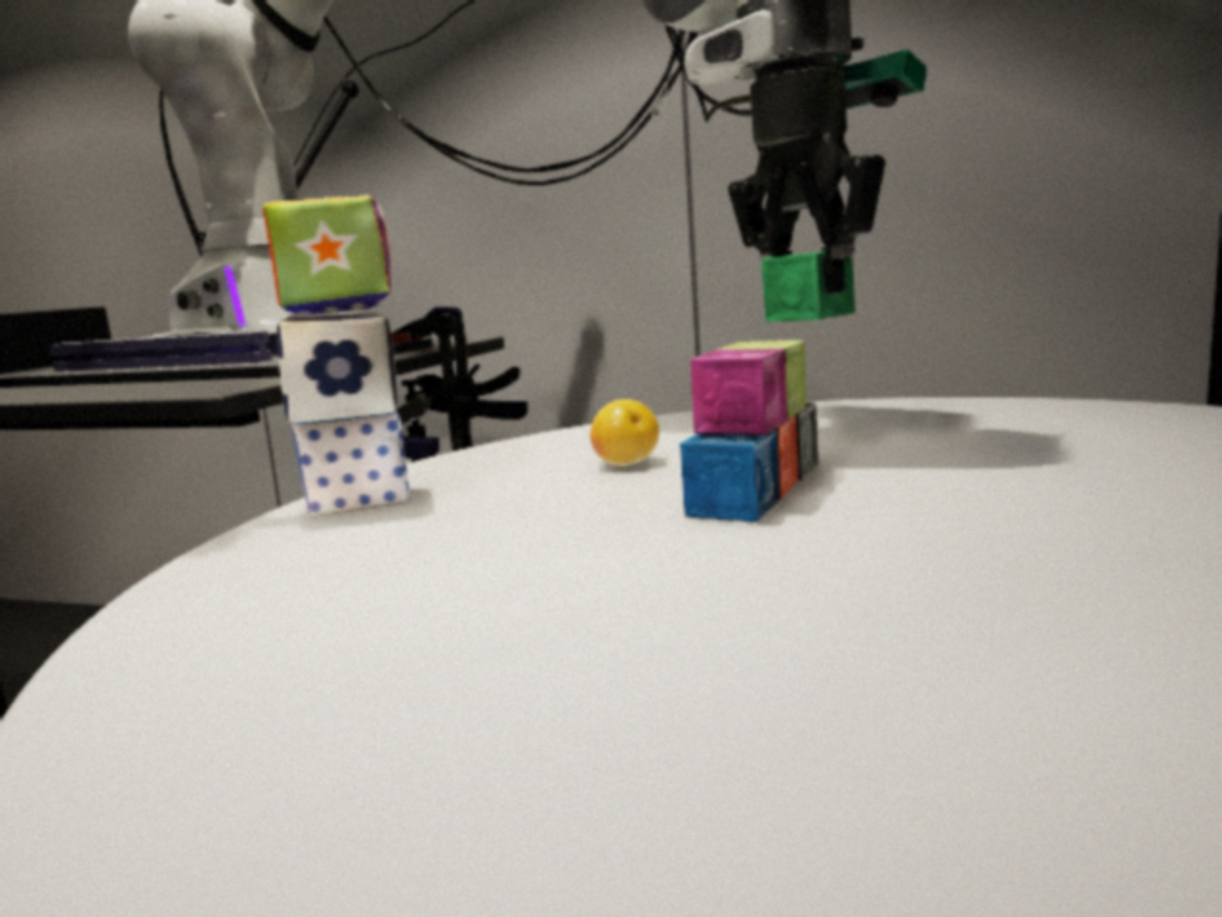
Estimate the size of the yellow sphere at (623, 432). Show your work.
Physical span ≈ 6.0 cm
Endpoints: (590, 432), (658, 432)
Apparent span = 658 - 590 = 68 px
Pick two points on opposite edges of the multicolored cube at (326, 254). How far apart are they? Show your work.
Physical span ≈ 8.4 cm
Endpoints: (271, 260), (389, 248)
Apparent span = √((389 - 271)² + (260 - 248)²) = 119 px
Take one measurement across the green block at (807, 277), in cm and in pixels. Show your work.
Physical span ≈ 5.3 cm
Endpoints: (806, 254), (810, 320)
Apparent span = √((810 - 806)² + (320 - 254)²) = 66 px
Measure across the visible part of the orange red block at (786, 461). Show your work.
Physical span ≈ 5.3 cm
Endpoints: (785, 422), (788, 490)
Apparent span = √((788 - 785)² + (490 - 422)²) = 68 px
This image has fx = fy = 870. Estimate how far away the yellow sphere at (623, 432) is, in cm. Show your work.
Depth = focal length · physical span / apparent span = 870 · 6.0 / 68 = 76.8 cm
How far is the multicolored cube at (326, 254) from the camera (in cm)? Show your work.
Depth = focal length · physical span / apparent span = 870 · 8.4 / 119 = 61.4 cm
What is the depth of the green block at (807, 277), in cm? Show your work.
Depth = focal length · physical span / apparent span = 870 · 5.3 / 66 = 69.9 cm
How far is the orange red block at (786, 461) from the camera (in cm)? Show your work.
Depth = focal length · physical span / apparent span = 870 · 5.3 / 68 = 67.8 cm
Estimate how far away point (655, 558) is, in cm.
53.0
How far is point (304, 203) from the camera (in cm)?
63.1
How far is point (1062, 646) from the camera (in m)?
0.379
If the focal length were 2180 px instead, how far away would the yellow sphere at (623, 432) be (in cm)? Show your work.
Depth = focal length · physical span / apparent span = 2180 · 6.0 / 68 = 192.4 cm
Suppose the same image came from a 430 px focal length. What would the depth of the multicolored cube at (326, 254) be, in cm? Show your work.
Depth = focal length · physical span / apparent span = 430 · 8.4 / 119 = 30.4 cm
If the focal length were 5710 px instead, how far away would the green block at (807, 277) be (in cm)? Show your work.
Depth = focal length · physical span / apparent span = 5710 · 5.3 / 66 = 458.5 cm
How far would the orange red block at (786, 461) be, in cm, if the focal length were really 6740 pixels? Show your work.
Depth = focal length · physical span / apparent span = 6740 · 5.3 / 68 = 525.3 cm
